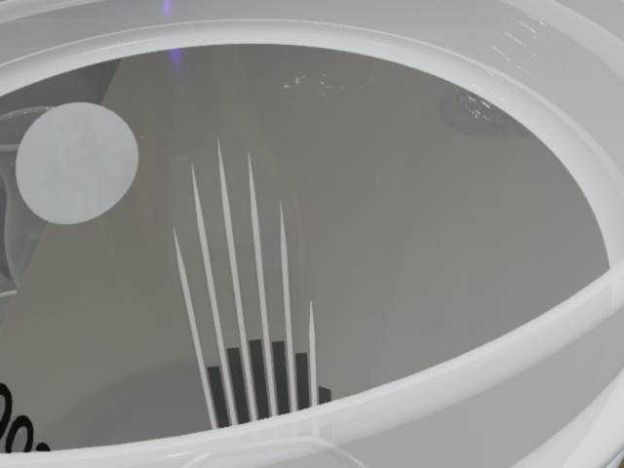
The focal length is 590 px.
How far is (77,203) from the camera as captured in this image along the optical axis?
0.337 feet

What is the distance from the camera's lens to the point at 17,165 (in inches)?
3.61

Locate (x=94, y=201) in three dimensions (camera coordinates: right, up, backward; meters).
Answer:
(-0.039, 0.006, -0.105)

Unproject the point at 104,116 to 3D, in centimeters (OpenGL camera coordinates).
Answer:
(-3.5, 2.0, -9.9)

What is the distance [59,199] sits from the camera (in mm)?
100

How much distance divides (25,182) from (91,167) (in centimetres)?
1.1

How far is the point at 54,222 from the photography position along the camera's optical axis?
0.330ft

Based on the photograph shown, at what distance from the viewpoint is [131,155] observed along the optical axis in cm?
10.5

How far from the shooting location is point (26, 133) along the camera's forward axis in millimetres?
91

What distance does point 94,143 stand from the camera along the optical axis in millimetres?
100

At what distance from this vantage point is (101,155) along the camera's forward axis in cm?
10.2

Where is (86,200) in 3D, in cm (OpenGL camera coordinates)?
(-4.0, 0.6, -10.4)

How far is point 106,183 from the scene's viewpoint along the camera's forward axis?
10.5 cm
